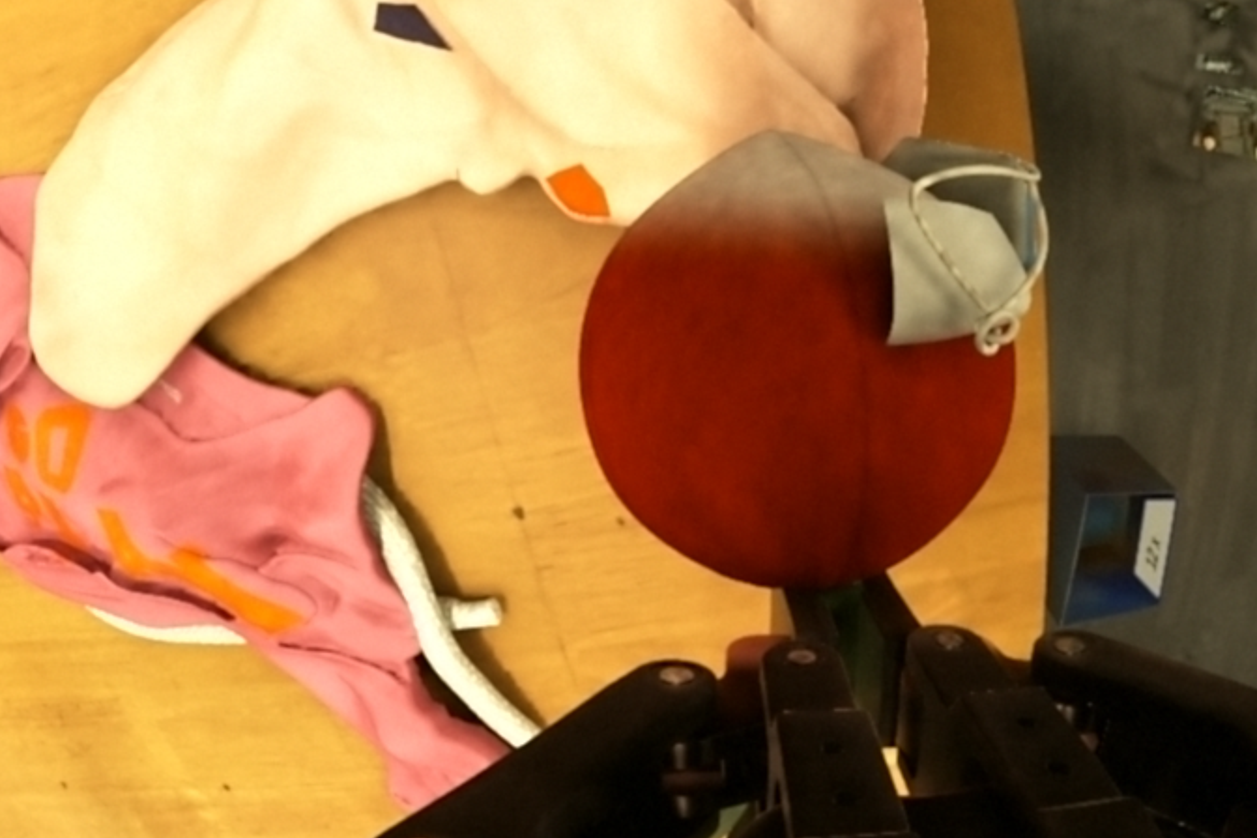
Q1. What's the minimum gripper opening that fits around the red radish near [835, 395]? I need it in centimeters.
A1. 7.0

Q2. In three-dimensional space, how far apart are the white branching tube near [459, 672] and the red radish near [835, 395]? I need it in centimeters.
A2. 28.7

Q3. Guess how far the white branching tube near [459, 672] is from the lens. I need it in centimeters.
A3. 35.5

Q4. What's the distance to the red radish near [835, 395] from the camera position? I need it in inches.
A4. 4.5

